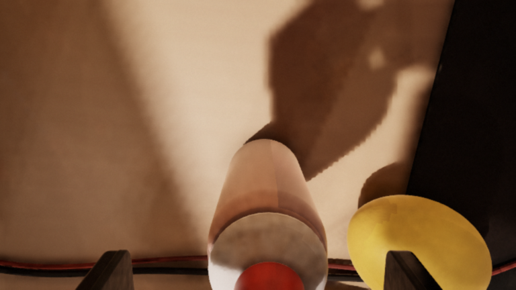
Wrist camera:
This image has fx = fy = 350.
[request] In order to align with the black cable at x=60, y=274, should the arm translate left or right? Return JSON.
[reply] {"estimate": "left"}
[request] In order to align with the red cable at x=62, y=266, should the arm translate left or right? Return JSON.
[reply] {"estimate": "left"}
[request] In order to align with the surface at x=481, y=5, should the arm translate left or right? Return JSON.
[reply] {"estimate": "right"}
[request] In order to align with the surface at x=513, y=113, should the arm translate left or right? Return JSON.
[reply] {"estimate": "right"}
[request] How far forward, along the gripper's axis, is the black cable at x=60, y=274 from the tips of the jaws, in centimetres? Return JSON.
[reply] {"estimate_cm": 8.9}
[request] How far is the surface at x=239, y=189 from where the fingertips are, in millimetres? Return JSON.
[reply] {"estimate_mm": 25}
